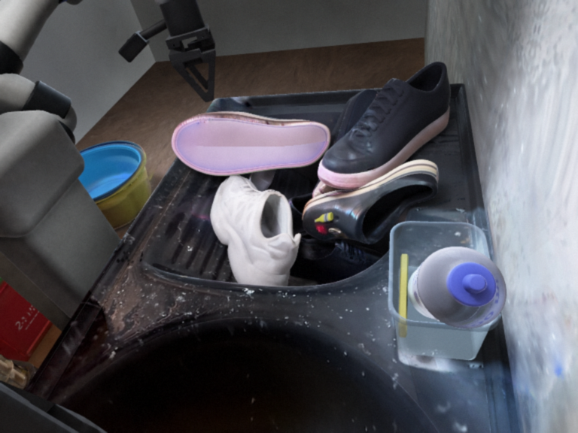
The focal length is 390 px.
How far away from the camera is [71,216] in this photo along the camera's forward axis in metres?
0.725

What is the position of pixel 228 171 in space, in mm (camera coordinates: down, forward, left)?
(-82, 699, 109)

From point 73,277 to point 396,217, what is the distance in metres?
0.598

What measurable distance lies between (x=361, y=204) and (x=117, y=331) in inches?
14.80

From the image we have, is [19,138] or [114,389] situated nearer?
[114,389]

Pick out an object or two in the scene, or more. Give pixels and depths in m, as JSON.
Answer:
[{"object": "white sneaker", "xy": [248, 232], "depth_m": 0.588}, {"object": "yellow strip", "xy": [404, 298], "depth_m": 0.431}, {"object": "black clog", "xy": [381, 195], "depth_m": 0.554}]

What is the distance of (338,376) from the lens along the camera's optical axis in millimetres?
460

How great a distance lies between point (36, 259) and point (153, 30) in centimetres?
43.2

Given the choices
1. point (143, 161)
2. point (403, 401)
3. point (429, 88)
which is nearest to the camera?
point (403, 401)

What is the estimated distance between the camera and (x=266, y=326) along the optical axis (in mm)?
484

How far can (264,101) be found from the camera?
86.3 centimetres

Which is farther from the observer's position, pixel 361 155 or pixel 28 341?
pixel 28 341

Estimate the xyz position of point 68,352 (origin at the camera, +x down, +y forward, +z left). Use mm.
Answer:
(172, 491, 277)

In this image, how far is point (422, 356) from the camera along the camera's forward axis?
418 mm

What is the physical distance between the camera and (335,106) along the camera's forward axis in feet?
2.686

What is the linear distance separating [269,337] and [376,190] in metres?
0.256

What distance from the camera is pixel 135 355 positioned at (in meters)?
0.483

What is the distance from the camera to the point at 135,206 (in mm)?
1909
